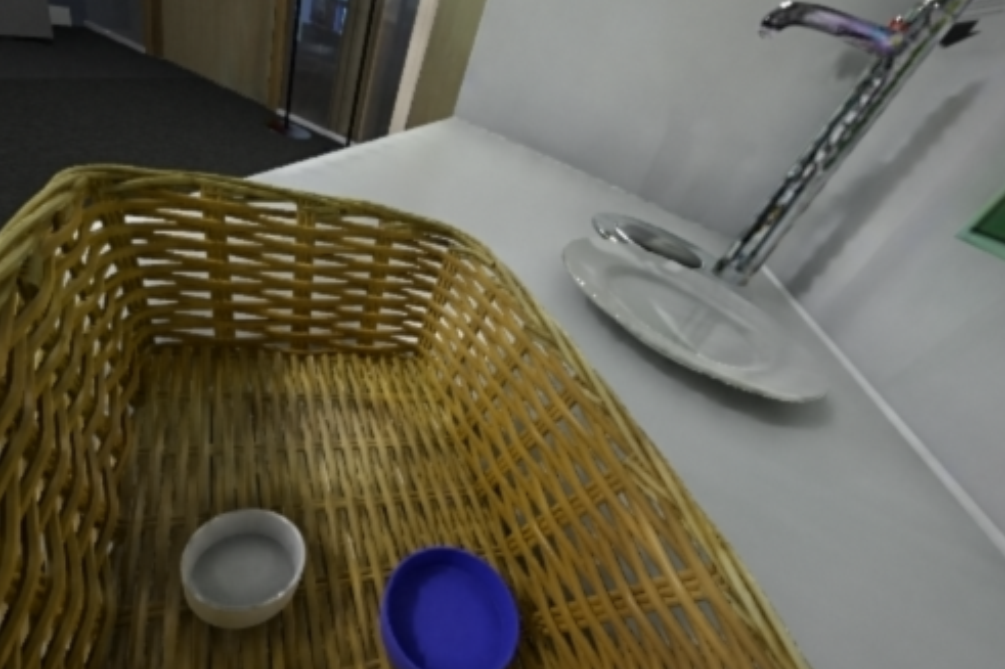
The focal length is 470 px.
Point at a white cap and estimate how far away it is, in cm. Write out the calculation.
Position in the image: (248, 557)
Edge pixels: (242, 509), (242, 627)
Span in the image = 627 - 509 = 118 px
Real span: about 3.1 cm
Distance = focal length * real span / span in the image = 470 * 3.1 / 118 = 12.3 cm
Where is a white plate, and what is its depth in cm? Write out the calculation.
Position in the image: (694, 340)
Edge pixels: (563, 255), (826, 386)
Span in the image = sqrt((826 - 563)^2 + (386 - 255)^2) = 294 px
Real span: about 22.5 cm
Distance = focal length * real span / span in the image = 470 * 22.5 / 294 = 36.0 cm
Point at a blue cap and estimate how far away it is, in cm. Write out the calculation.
Position in the image: (467, 608)
Edge pixels: (387, 650), (509, 589)
Span in the image = sqrt((509 - 387)^2 + (650 - 589)^2) = 136 px
Real span: about 4.1 cm
Distance = focal length * real span / span in the image = 470 * 4.1 / 136 = 14.2 cm
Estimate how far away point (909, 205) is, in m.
0.513
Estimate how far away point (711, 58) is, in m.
0.731
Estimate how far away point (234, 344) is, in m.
0.199
